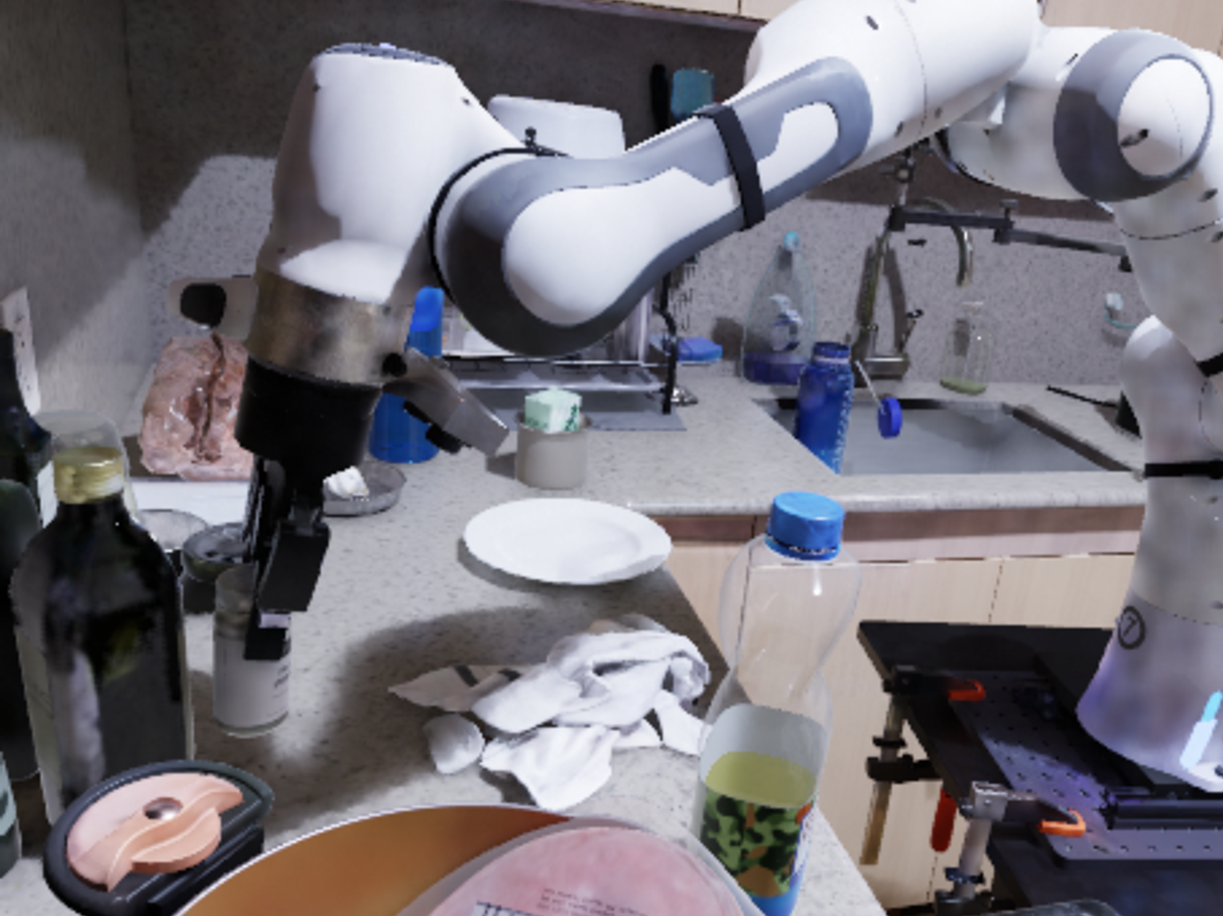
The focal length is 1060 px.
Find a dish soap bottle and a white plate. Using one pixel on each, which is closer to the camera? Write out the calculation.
Dish soap bottle: at (763, 359), depth ≈ 190.7 cm
White plate: at (534, 545), depth ≈ 116.0 cm
Compare the depths: 116.0 < 190.7
Closer: white plate
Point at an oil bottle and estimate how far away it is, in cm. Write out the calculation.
Location: (782, 674)
Edges: (703, 721), (829, 746)
Apparent size = √((829 - 703)² + (746 - 721)²) = 128 px
True size ≈ 7.3 cm
Distance from the camera = focal length · true size / apparent size = 1060 · 7.3 / 128 = 60.5 cm
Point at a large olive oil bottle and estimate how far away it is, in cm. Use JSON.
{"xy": [119, 699], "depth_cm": 63.3}
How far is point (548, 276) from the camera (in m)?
0.517
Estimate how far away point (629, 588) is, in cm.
109.6
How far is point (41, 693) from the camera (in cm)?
63.0
